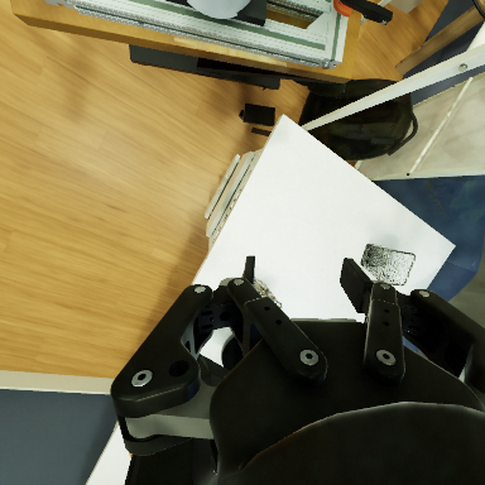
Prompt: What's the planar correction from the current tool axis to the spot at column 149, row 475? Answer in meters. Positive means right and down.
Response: -0.172, 0.293

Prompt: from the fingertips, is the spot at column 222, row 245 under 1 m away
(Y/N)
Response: Y

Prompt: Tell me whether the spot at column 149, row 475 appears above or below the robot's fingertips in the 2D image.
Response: below

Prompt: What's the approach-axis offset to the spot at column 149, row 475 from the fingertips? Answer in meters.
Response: 0.014

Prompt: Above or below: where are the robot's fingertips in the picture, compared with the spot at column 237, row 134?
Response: below

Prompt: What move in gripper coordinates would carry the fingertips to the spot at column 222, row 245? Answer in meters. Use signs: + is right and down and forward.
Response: -0.131, 0.141, 0.394

